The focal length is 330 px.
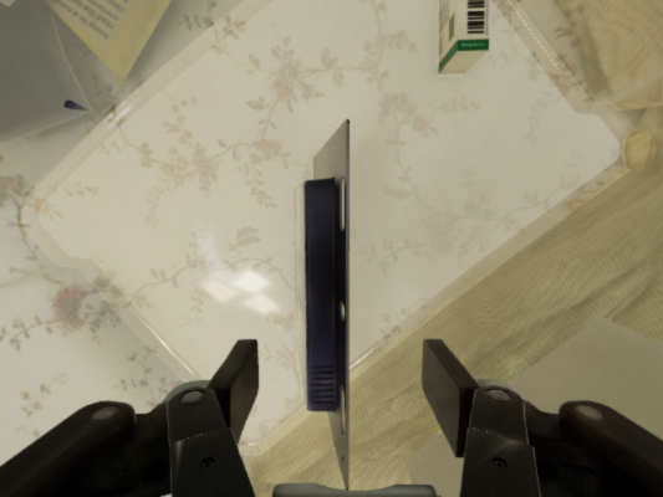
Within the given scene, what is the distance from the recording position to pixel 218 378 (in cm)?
9.8

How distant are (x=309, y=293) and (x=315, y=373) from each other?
5.0 cm

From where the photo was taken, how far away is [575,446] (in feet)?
0.248

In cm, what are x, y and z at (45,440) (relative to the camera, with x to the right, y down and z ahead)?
(-5.9, 4.0, 6.9)

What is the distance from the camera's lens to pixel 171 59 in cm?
28.4

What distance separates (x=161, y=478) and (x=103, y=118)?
0.309 m

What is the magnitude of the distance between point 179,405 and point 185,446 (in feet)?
0.072

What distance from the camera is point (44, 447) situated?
0.219 feet

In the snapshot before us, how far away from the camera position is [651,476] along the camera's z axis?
62 millimetres

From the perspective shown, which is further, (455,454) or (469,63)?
(469,63)

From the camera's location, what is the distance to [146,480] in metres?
0.077

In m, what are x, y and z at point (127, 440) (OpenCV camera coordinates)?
(-0.047, 0.044, 0.076)

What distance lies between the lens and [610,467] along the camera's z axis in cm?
7.4

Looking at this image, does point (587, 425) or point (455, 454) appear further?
point (455, 454)

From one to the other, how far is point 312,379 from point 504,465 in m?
0.160

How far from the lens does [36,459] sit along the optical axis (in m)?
0.064

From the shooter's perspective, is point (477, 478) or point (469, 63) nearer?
point (477, 478)
